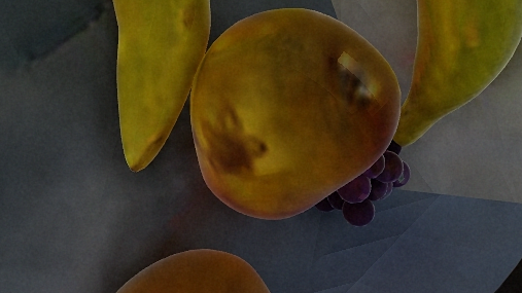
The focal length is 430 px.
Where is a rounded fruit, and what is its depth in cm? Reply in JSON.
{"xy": [289, 148], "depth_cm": 13.0}
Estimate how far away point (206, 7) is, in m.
0.156
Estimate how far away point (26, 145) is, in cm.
15.2
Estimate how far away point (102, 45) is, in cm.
16.8
